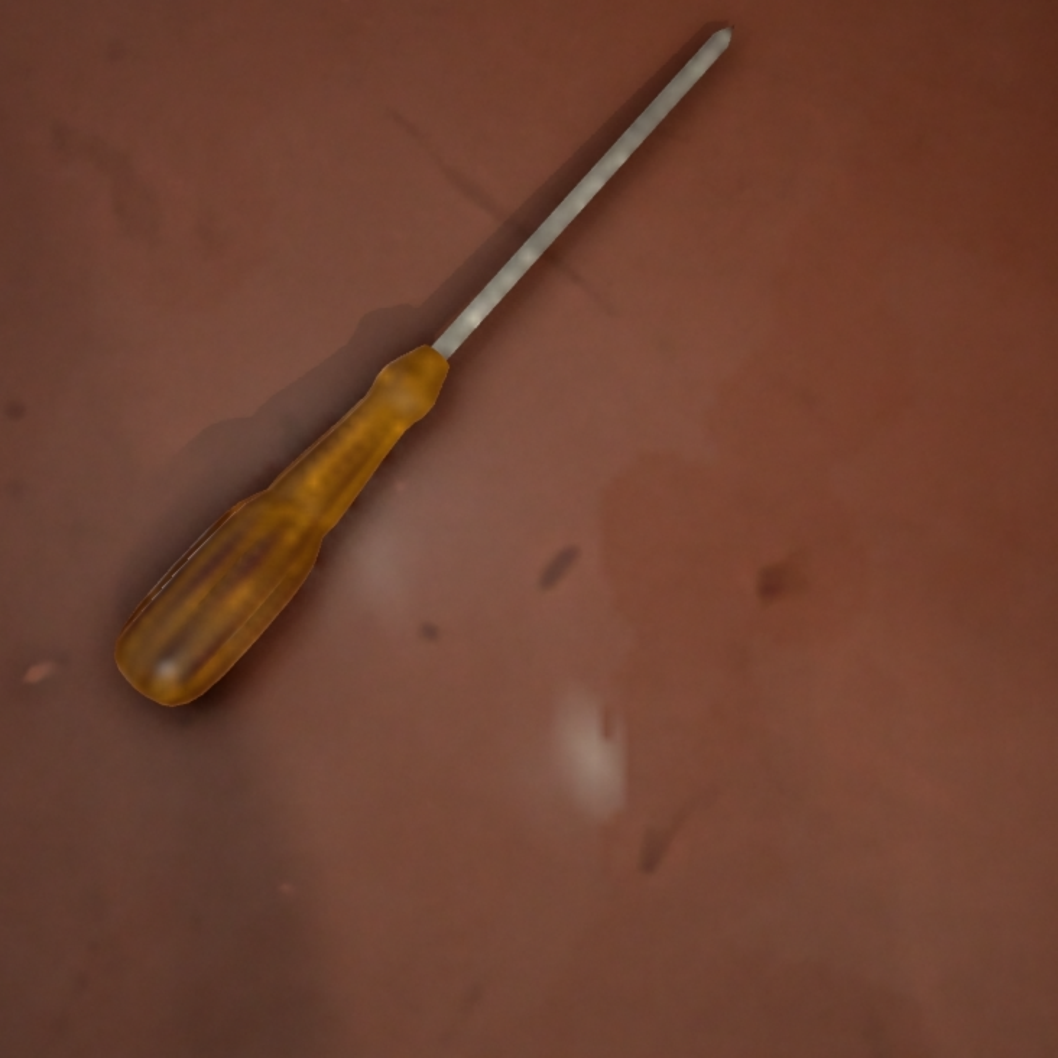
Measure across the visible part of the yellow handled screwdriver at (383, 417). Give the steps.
True size: about 21.4 cm
Edges: (136, 688), (729, 40)
Size in pixels = sqrt((729 - 136)^2 + (688 - 40)^2) = 878 px
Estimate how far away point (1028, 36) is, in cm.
42.4
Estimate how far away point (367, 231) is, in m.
0.409
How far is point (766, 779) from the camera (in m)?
0.373
